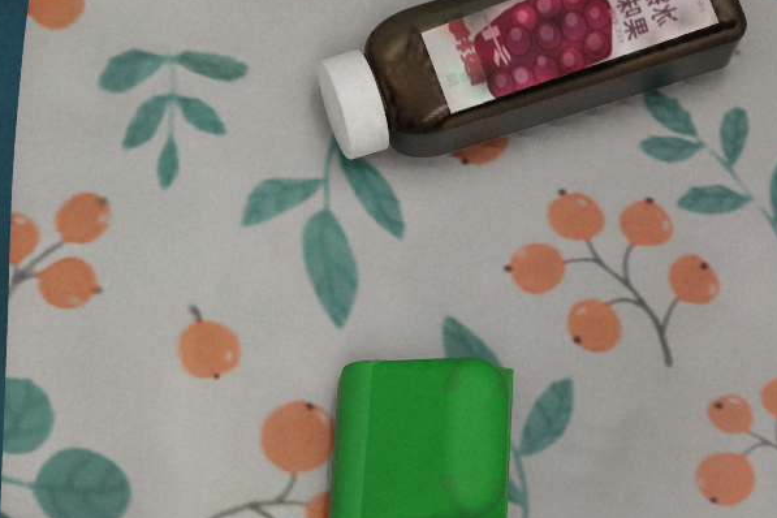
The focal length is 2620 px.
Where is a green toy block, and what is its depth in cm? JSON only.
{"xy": [453, 492], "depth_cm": 95.8}
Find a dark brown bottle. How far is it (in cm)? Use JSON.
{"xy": [626, 30], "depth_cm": 101.9}
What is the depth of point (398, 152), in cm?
103.9
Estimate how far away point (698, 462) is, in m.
1.026
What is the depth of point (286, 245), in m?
1.040
